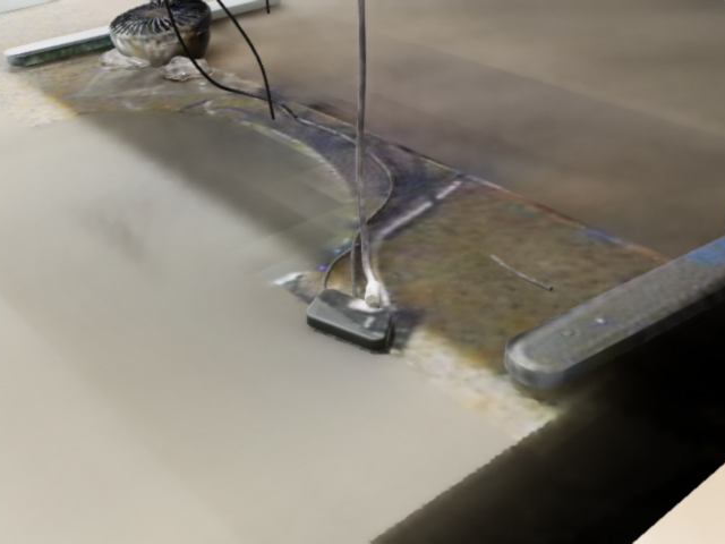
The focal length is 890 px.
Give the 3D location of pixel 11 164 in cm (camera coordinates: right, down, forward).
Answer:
(-54.4, -16.6, 140.6)

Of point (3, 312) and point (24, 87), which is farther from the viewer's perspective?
point (24, 87)

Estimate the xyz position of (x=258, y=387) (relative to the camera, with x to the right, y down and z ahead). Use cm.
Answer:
(-10.4, 11.6, 90.6)

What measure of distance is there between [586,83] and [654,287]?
760mm

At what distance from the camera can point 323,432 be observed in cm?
84.3

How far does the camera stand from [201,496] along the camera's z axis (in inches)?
30.66

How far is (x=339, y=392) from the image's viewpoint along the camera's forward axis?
89.3 centimetres

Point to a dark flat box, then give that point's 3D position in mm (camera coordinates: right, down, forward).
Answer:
(327, 312), at (-38, 44, 987)

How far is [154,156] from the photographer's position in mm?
1413

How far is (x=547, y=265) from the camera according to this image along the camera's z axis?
3.560 ft

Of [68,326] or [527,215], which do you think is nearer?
[68,326]

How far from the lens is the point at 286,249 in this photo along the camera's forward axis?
1.144 meters

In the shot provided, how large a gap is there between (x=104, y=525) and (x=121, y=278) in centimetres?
40.7

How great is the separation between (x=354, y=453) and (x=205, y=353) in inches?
9.01

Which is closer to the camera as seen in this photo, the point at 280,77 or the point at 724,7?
the point at 280,77

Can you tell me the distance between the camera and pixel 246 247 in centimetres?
115.3

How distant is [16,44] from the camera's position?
6.429ft

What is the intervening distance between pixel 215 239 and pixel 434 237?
0.285m
